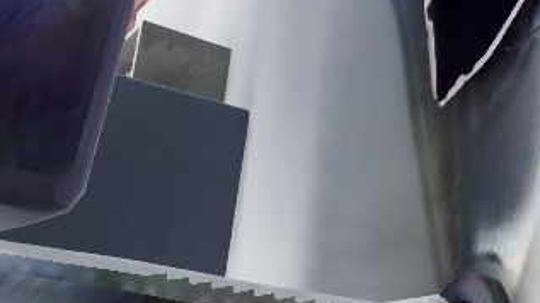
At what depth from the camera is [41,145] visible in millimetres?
233

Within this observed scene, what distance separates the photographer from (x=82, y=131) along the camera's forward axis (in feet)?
0.799

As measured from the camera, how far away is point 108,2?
0.824 feet

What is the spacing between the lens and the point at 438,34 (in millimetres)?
303

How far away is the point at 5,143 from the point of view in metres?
0.228

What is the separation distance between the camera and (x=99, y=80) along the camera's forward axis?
25.0 cm

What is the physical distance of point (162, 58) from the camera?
0.489 meters

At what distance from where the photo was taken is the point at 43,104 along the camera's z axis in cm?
23.5
